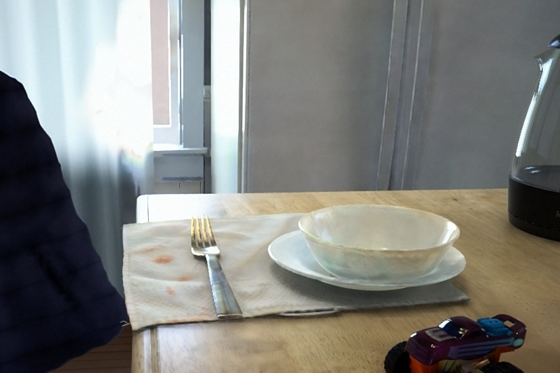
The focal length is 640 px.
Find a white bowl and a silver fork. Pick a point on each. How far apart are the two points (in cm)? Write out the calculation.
White bowl: at (326, 232), depth ≈ 60.9 cm
Silver fork: at (224, 291), depth ≈ 52.7 cm
Gap in the image plane ≈ 11.1 cm
Depth gap = 60.9 - 52.7 = 8.2 cm
Distance = √(gap in the image plane² + depth gap²) = √(11.1² + 8.2²) = 13.8 cm
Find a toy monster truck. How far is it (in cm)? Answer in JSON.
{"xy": [452, 351], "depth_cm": 37.2}
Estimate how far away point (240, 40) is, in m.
1.652
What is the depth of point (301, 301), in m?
0.524
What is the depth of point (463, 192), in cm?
89.3
